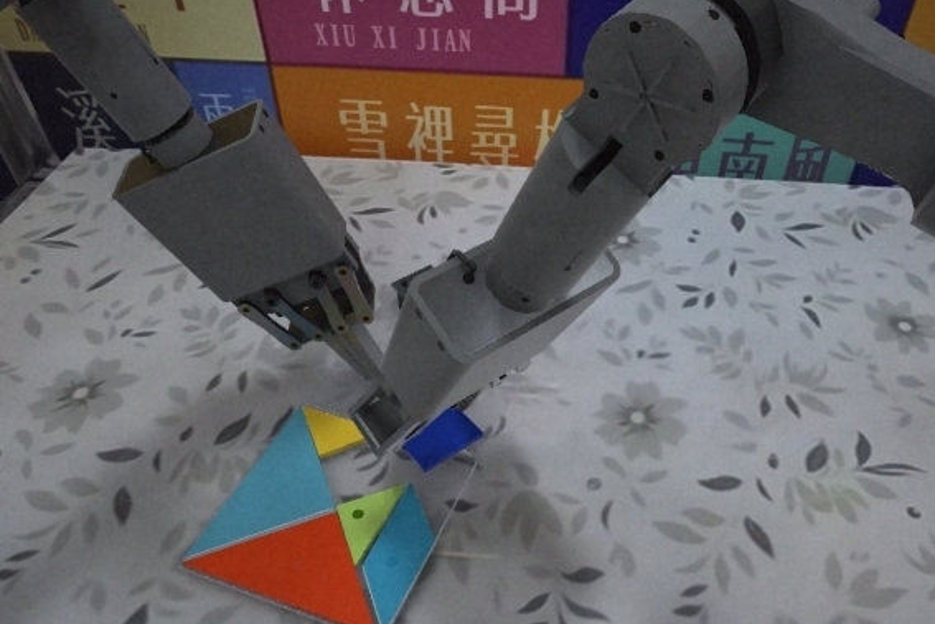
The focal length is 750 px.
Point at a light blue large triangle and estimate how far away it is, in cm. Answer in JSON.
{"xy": [287, 461], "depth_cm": 52.0}
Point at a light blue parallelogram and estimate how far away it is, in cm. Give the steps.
Location: (393, 576)
Edge pixels: (372, 546), (418, 570)
Apparent span = √((418 − 372)² + (570 − 546)²) = 52 px
Physical span ≈ 3.4 cm
Depth = focal length × physical span ÷ apparent span = 750 × 3.4 ÷ 52 = 49.0 cm
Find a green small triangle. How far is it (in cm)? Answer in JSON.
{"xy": [363, 525], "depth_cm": 48.5}
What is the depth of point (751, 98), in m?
0.224
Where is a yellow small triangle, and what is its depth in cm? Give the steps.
Location: (335, 428)
Edge pixels: (312, 432), (349, 419)
Apparent span = √((349 − 312)² + (432 − 419)²) = 39 px
Physical span ≈ 2.8 cm
Depth = focal length × physical span ÷ apparent span = 750 × 2.8 ÷ 39 = 53.8 cm
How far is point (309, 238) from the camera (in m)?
0.463
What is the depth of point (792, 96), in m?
0.231
